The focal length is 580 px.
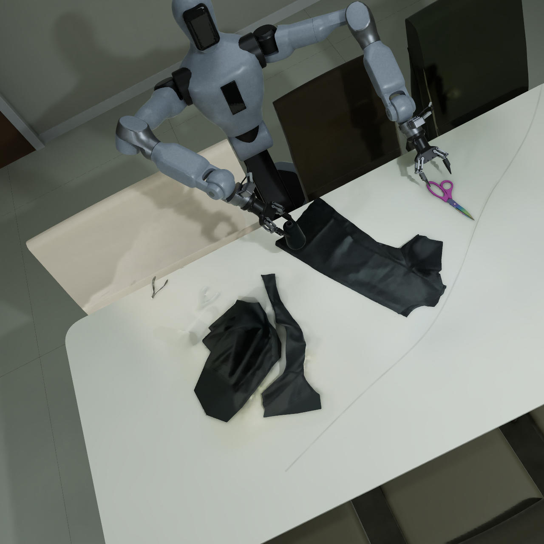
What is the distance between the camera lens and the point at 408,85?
3498 millimetres

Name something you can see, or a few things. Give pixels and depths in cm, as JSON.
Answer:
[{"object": "purple handled scissors", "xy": [460, 208], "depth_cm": 208.4}, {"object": "dark fabric strip", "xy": [295, 386], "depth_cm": 191.3}, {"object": "black thread cone", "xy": [292, 227], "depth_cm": 196.8}]

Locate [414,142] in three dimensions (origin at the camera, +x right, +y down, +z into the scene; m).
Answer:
(0.513, -0.467, 2.087)

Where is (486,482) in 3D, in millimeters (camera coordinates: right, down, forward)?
(704, 689, 1902)

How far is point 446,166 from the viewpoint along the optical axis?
2121mm

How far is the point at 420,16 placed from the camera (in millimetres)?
2330

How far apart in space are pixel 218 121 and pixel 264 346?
91.1 cm

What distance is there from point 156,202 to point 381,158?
1005 millimetres

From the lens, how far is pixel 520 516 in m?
1.684

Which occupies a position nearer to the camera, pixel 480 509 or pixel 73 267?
pixel 480 509

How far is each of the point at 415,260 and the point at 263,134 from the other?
87.8cm

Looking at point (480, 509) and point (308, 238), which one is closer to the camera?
point (480, 509)

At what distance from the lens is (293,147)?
7.951ft

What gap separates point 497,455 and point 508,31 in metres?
1.704

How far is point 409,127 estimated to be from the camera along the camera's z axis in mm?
2064

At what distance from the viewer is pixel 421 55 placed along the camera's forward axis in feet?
7.822

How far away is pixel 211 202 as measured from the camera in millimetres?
2411
